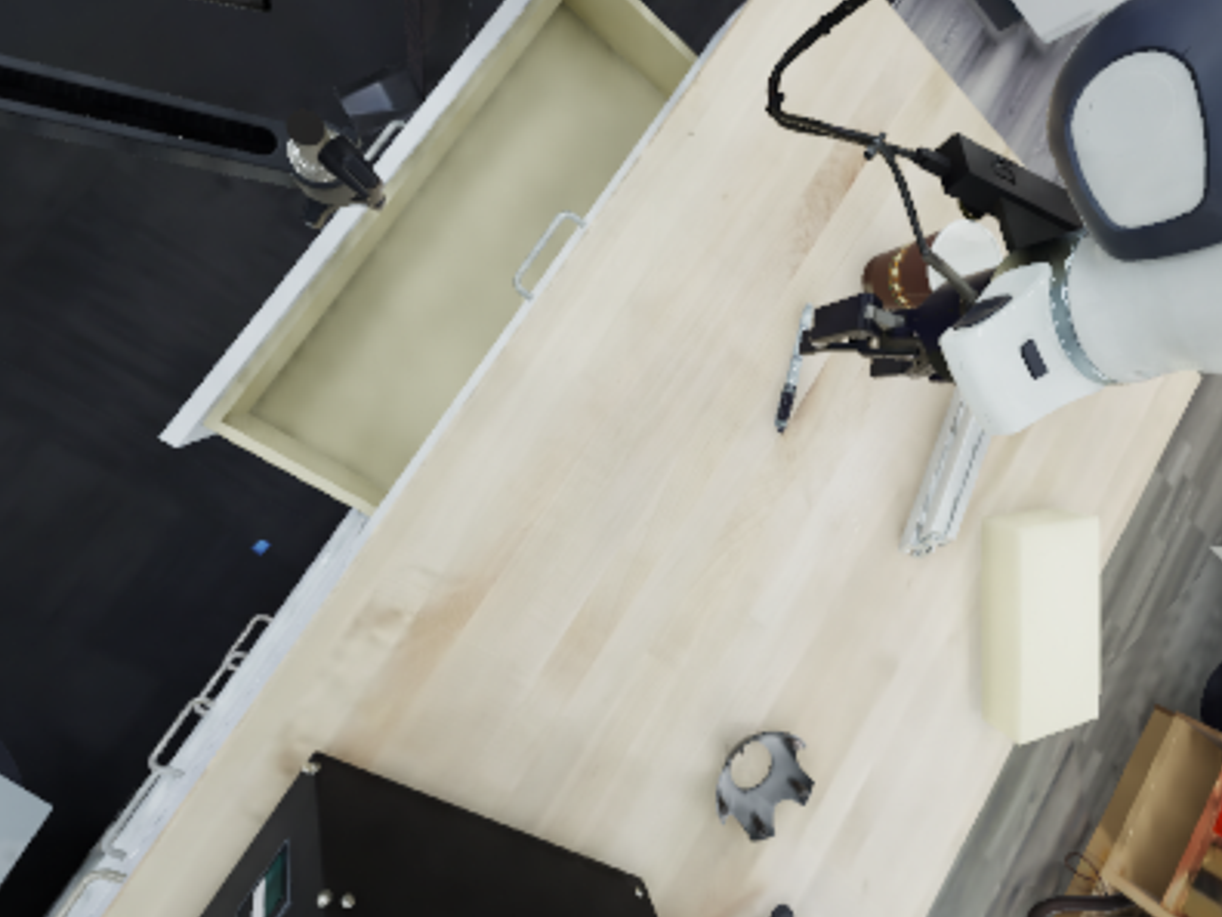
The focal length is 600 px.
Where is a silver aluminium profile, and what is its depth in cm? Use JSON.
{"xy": [955, 436], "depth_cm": 67.3}
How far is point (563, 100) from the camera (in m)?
0.83
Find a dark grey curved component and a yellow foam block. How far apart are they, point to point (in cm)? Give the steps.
Dark grey curved component: at (745, 807), depth ~ 62.9 cm
Yellow foam block: at (1063, 597), depth ~ 70.9 cm
Difference across the image ~ 43.5 cm
Depth difference = 70.9 - 62.9 = 8.0 cm
Distance = sqrt(difference across the image**2 + depth difference**2) = sqrt(43.5**2 + 8.0**2) = 44.2 cm
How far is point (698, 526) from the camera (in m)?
0.60
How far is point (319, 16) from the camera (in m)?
1.22
